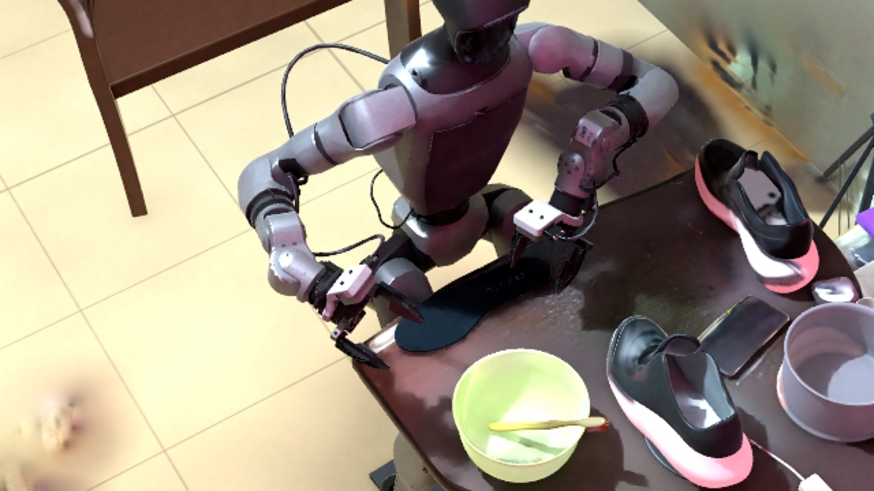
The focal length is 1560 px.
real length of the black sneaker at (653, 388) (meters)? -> 0.28
